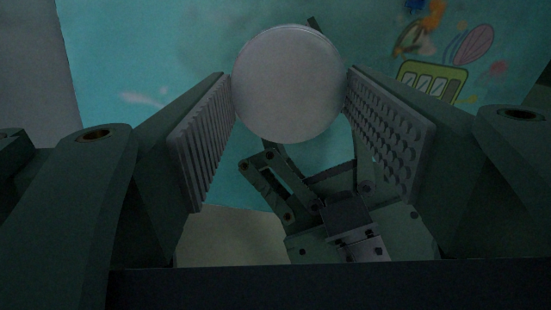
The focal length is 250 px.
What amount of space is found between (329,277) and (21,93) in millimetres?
282

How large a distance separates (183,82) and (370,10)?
184mm

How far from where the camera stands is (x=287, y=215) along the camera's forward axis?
0.561 feet

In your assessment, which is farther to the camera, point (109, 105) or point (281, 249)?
point (281, 249)

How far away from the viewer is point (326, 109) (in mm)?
115

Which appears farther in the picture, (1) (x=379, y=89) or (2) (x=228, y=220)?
(2) (x=228, y=220)

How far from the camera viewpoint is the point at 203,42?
23.1 cm

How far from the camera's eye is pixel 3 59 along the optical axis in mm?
184

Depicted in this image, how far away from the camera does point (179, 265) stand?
0.607m

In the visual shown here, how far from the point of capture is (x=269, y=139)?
0.122 meters

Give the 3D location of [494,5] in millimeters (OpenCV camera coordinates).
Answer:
(189, -129, 216)

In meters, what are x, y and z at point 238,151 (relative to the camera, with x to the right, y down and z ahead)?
(-0.042, -0.003, 0.287)

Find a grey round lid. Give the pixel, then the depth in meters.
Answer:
[285,99], 0.112 meters

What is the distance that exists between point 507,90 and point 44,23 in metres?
0.434

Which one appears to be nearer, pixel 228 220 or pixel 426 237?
pixel 426 237

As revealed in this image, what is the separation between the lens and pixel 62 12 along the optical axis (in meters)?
0.219

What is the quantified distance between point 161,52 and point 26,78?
4.19 inches

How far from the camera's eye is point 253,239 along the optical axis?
71.0cm
